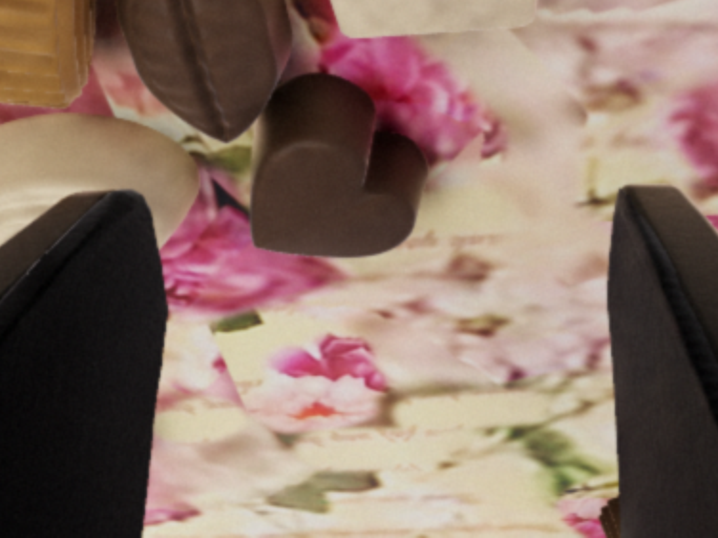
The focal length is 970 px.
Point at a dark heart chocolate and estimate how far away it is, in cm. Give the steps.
Location: (298, 176)
Endpoints: (339, 76), (339, 257)
Size in pixels = 257 - 76 = 181 px
Physical size ≈ 2.7 cm
Distance from the camera = focal length * physical size / size in pixels = 970 * 2.7 / 181 = 14.5 cm
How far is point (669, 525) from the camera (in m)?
0.061
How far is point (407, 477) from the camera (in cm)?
22.3
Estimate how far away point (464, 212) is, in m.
0.159
